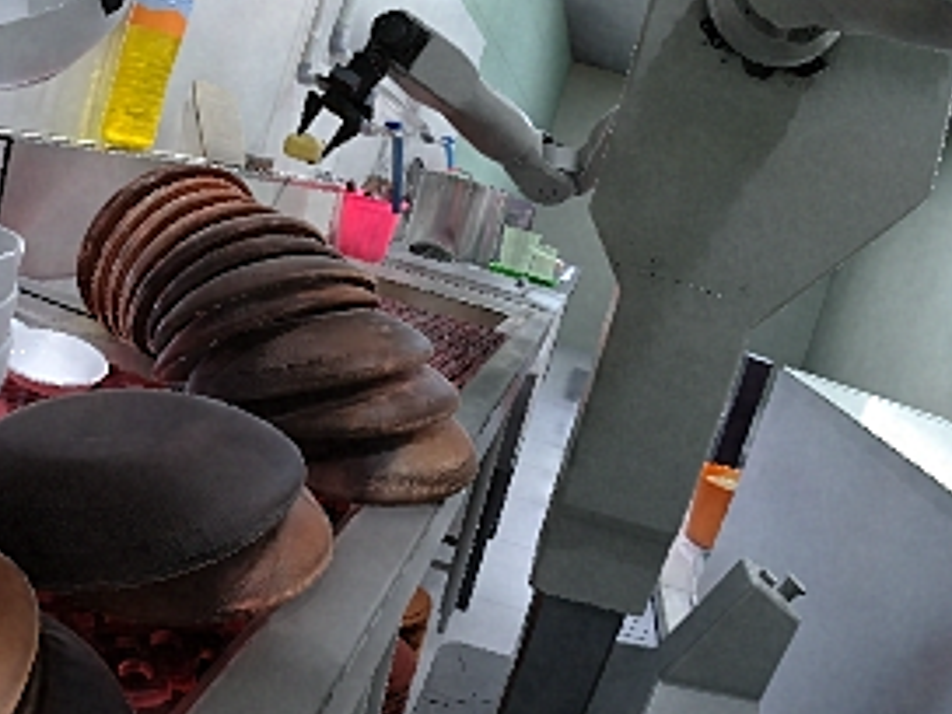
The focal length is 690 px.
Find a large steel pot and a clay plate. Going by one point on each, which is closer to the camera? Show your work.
Large steel pot: at (446, 211), depth ≈ 199.4 cm
Clay plate: at (57, 491), depth ≈ 22.6 cm
Compare the depths: 22.6 < 199.4
Answer: clay plate
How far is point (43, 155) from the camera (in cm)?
59.1
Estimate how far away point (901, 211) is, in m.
0.705
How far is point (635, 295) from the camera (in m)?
0.750
